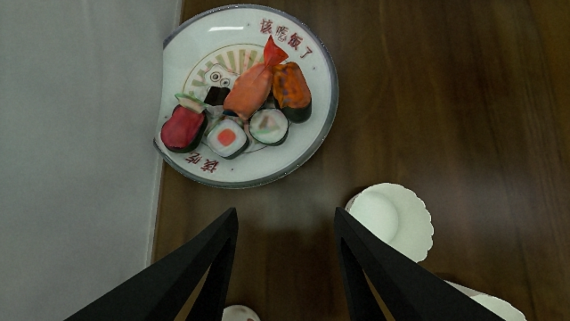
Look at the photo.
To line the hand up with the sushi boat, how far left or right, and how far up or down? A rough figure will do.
Right 0cm, up 4cm
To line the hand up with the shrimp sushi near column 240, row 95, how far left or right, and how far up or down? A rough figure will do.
Left 4cm, up 4cm
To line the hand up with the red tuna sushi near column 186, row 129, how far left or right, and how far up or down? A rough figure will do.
Left 9cm, up 1cm
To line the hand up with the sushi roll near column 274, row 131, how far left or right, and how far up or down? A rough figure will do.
Left 1cm, up 1cm
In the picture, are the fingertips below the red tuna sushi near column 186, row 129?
Yes
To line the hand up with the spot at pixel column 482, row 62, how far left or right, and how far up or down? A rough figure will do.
Right 21cm, up 6cm
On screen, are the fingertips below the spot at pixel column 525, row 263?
No
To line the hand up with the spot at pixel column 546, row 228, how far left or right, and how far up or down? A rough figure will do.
Right 23cm, down 7cm
